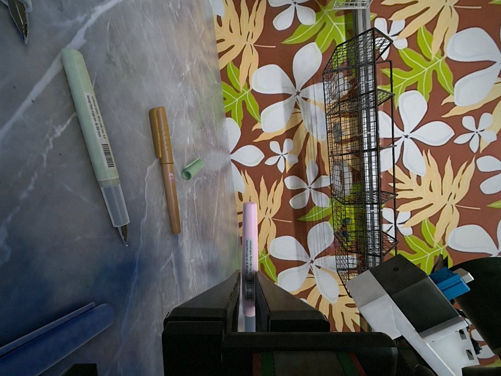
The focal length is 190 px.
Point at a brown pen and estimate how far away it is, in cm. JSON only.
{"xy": [158, 138], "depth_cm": 18.5}
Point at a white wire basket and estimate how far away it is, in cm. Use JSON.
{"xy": [334, 8], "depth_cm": 45.0}
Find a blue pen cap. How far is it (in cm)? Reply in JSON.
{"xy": [44, 358], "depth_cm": 7.8}
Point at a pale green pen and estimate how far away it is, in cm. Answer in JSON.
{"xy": [116, 210], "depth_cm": 12.6}
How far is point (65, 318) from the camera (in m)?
0.091
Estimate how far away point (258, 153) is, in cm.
55.7
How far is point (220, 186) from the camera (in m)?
0.416
